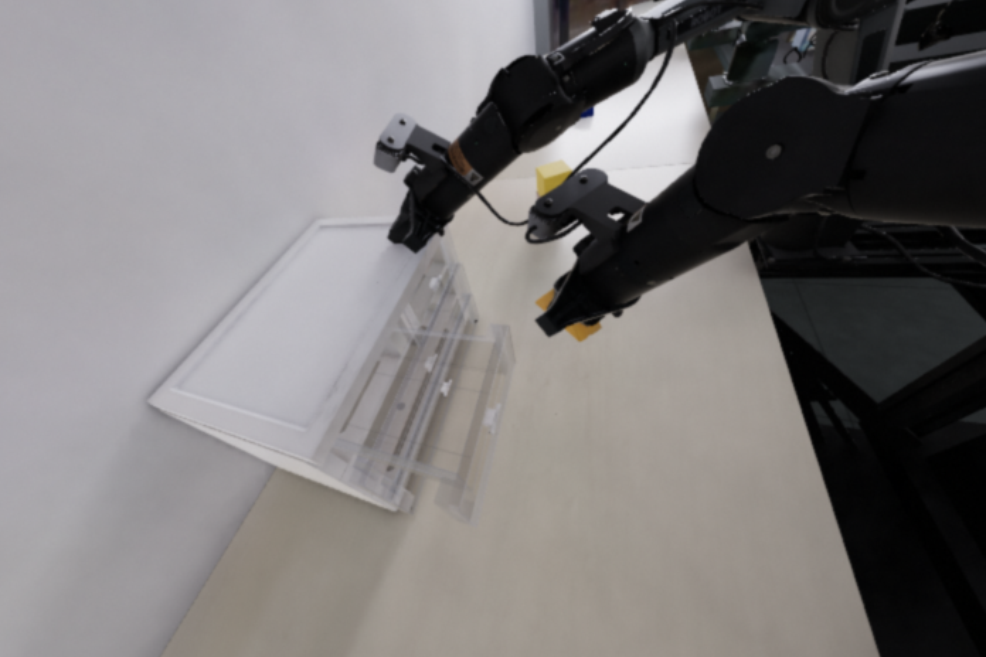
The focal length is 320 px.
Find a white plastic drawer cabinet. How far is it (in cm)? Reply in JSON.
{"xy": [340, 324], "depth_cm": 36.6}
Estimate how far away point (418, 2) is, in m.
0.78
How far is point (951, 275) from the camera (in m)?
0.46
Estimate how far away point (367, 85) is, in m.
0.64
